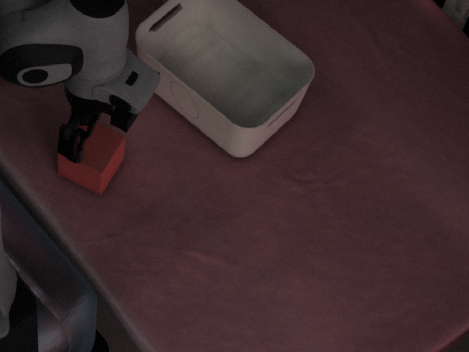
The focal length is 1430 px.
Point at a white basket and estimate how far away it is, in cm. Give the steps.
Position in the image: (261, 93)
Edge pixels: (154, 11), (287, 120)
Span in the image = sqrt((287 - 154)**2 + (120 - 11)**2) = 172 px
Real span ~ 25.8 cm
Depth = focal length * real span / span in the image = 1430 * 25.8 / 172 = 214.5 cm
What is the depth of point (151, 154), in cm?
214.3
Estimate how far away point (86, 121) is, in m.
1.947
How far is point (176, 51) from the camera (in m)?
2.233
